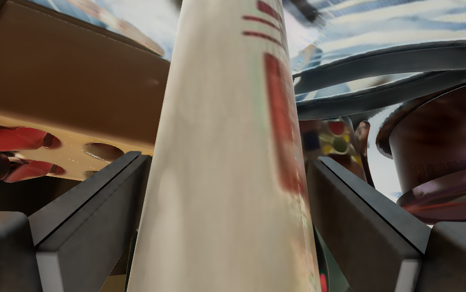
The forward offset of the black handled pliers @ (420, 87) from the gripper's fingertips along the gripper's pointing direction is 110 millimetres.
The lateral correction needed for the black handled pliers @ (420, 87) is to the right.
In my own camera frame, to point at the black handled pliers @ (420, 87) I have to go up.
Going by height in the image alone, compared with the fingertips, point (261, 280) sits lower.
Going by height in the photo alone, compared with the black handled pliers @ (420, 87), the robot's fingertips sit lower.
